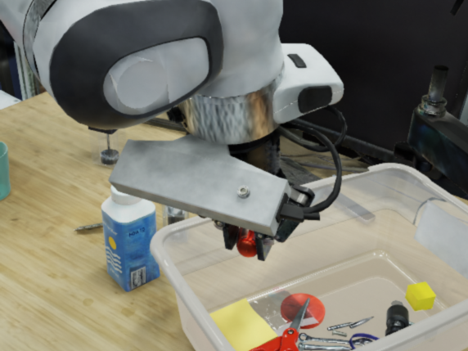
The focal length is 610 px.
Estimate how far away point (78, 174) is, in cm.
106.0
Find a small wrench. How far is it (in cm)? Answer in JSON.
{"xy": [324, 339], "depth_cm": 76.7}
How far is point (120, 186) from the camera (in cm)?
46.3
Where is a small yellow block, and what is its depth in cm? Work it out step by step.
Pixel: (415, 295)
Opposite edges: (406, 299), (435, 293)
Apparent size = √((435 - 406)² + (299 - 293)²) = 30 px
Actual size ≈ 3.9 cm
Distance from the camera = focal length · actual size / apparent size = 610 · 3.9 / 30 = 79.3 cm
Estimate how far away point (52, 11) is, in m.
0.358
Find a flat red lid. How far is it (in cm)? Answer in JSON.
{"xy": [312, 308], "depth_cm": 80.2}
